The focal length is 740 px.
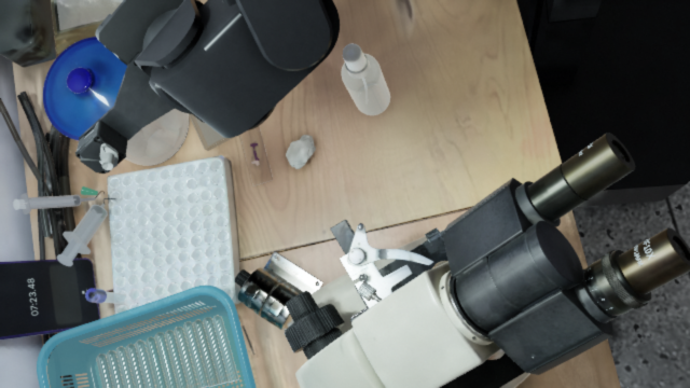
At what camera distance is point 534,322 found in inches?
17.86

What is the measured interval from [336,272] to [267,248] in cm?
8.6

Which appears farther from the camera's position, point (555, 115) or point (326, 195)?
point (555, 115)

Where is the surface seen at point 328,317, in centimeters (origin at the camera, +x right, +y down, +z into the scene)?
(-1.5, 11.4, 68.2)

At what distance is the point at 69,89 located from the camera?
29.54 inches

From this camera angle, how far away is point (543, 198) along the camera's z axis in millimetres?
456

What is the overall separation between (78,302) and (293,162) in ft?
0.96

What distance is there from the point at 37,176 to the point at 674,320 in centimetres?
139.9

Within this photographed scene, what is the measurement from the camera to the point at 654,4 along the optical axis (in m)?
1.56

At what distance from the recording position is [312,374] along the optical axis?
23.03 inches

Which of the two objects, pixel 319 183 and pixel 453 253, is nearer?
pixel 453 253

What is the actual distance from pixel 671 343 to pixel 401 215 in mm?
1118

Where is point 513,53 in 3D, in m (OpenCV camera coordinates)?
(0.191, -0.159, 0.836)

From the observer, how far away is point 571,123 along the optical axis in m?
1.55

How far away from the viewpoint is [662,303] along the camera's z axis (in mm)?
1681

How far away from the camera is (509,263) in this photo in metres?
0.45

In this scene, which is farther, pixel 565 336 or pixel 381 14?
pixel 381 14
